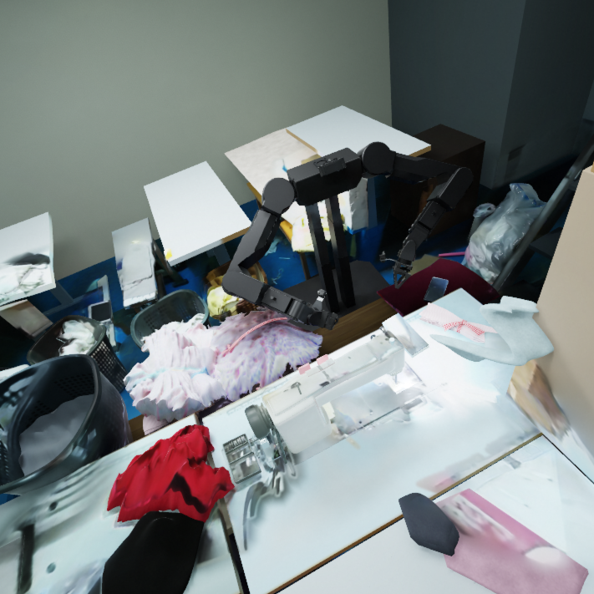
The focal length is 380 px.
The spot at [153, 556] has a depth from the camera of 3.1 feet.
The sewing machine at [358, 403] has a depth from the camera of 3.9 feet.
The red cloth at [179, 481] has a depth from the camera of 3.4 feet.
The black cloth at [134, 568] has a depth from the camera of 3.1 feet.
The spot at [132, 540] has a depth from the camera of 3.3 feet.
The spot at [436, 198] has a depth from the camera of 5.0 feet.
